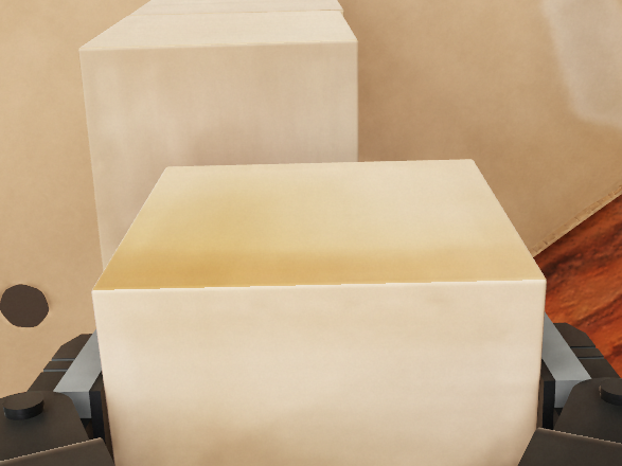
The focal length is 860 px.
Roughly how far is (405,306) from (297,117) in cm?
8.3

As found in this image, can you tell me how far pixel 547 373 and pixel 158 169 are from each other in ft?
0.340

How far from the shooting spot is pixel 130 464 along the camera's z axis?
4.89 inches

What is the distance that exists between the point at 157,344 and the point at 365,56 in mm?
265

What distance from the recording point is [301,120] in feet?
0.618

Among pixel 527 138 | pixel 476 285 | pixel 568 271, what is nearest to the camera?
pixel 476 285

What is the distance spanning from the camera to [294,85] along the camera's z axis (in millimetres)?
186

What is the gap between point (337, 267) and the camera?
11.9 cm

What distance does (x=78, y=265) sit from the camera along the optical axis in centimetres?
39.1

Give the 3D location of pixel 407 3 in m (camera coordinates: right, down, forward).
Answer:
(0.040, -0.095, 0.356)

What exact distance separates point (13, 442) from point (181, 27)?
132mm

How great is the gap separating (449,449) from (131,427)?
0.045m

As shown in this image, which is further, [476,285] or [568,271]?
[568,271]

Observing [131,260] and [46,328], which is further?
[46,328]

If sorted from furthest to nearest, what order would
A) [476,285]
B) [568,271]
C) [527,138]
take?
[568,271] > [527,138] > [476,285]

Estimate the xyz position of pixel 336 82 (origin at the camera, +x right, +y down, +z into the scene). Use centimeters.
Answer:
(0.6, -3.3, 18.6)

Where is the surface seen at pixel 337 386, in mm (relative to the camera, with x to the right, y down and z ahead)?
(4, 21, 119)

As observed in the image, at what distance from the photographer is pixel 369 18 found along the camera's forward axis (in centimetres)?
35.7

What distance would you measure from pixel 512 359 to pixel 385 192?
0.043 m

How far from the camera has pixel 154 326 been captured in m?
0.116

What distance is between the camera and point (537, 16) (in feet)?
1.176

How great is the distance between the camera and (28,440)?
0.341ft
